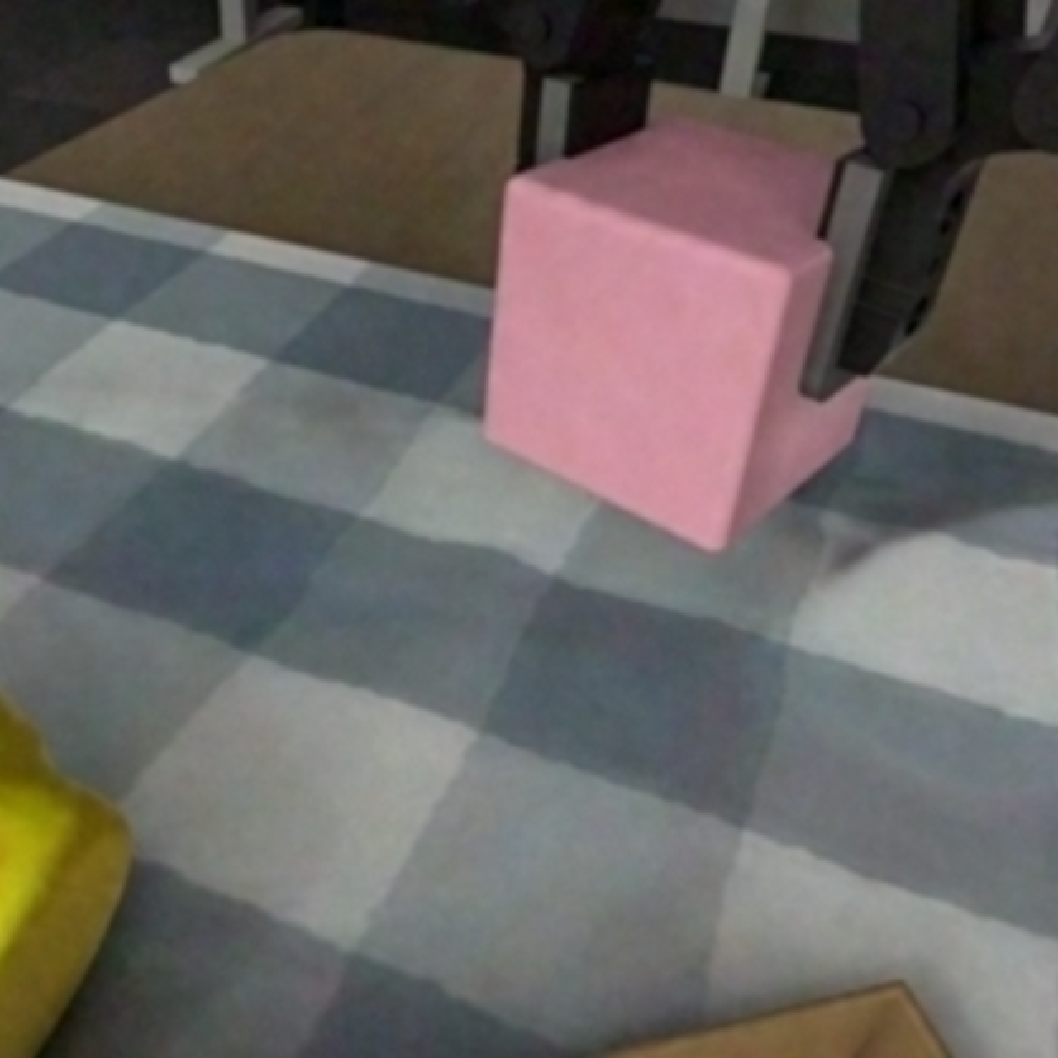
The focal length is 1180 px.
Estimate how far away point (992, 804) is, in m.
0.22
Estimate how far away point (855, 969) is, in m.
0.19
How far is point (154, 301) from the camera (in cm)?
37.1
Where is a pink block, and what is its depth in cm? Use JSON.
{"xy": [617, 242], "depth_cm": 17.3}
